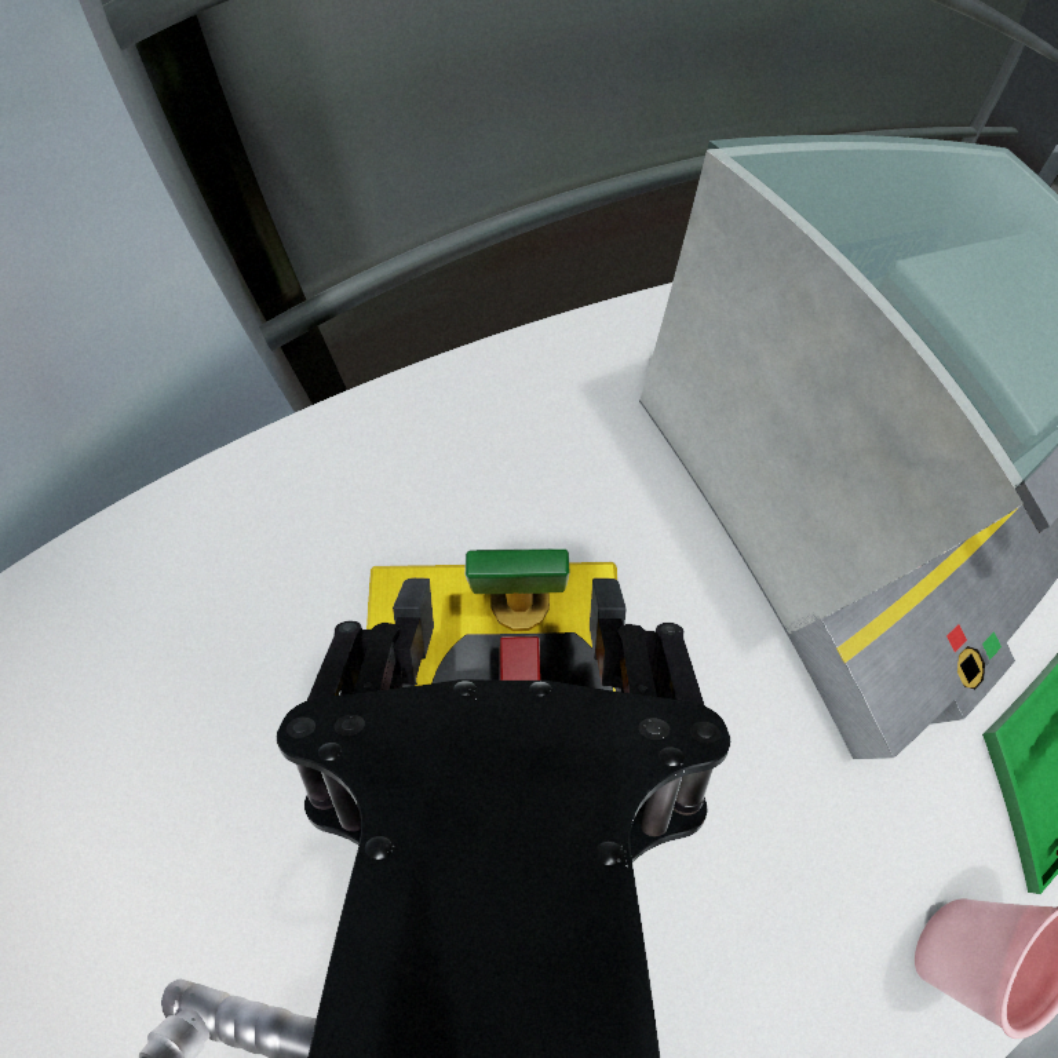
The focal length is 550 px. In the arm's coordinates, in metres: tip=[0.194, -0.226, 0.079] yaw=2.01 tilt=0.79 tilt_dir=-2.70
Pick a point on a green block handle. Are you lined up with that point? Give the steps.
Green block handle: at (520, 601)
Going straight down, the gripper lands at: (515, 641)
Error right in the picture ≈ 0.002 m
Error up in the picture ≈ 0.013 m
Picture right, in the arm's axes = (cos(yaw), sin(yaw)) = (cos(2.01), sin(2.01)) = (-0.425, 0.905)
Picture up, in the arm's axes = (-sin(yaw), cos(yaw)) = (-0.905, -0.425)
Move = error right · picture right + error up · picture up = 0.002 · (-0.425, 0.905) + 0.013 · (-0.905, -0.425) = (-0.013, -0.004) m
Target = tip + move = (0.194, -0.226) + (-0.013, -0.004) = (0.181, -0.230) m
Length of the move = √((-0.013)² + (-0.004)²) = 0.014 m
Lined up (within 0.02 m)? 0.014 < 0.02, so yes
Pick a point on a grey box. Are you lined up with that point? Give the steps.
Grey box: at (792, 328)
Going straight down, the gripper lands at: (515, 641)
Error right in the picture ≈ 0.095 m
Error up in the picture ≈ 0.086 m
Picture right, in the arm's axes = (cos(yaw), sin(yaw)) = (cos(2.01), sin(2.01)) = (-0.425, 0.905)
Picture up, in the arm's axes = (-sin(yaw), cos(yaw)) = (-0.905, -0.425)
Move = error right · picture right + error up · picture up = 0.095 · (-0.425, 0.905) + 0.086 · (-0.905, -0.425) = (-0.118, 0.049) m
Target = tip + move = (0.194, -0.226) + (-0.118, 0.049) = (0.076, -0.177) m
Length of the move = √((-0.118)² + 0.049²) = 0.128 m
Lined up (within 0.02 m)? 0.128 ≥ 0.02, so no
